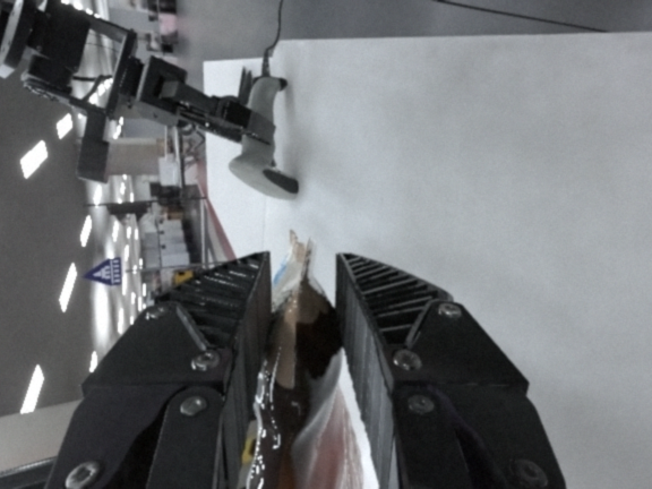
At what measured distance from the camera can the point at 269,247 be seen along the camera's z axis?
0.632 m

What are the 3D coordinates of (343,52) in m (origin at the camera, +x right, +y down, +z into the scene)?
(0.016, -0.190, 0.345)

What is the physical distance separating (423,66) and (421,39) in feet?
0.063

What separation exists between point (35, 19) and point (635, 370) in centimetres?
53.7

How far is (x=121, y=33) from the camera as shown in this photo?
0.381 m

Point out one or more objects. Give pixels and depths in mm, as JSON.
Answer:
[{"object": "light grey handheld scanner", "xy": [258, 170], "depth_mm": 446}]

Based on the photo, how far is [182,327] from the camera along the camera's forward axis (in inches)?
2.91

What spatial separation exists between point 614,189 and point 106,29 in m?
0.492

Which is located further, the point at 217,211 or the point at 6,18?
the point at 217,211

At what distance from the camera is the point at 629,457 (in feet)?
0.533

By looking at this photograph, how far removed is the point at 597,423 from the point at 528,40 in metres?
0.191

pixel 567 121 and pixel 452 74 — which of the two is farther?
pixel 452 74

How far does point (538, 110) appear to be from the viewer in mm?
184

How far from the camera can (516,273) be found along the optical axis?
0.202 meters

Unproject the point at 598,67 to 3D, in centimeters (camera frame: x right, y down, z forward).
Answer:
(11.7, -7.7, 16.0)

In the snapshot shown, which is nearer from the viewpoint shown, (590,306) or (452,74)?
(590,306)

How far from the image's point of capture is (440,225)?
0.819 feet

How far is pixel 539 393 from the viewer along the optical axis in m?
0.196
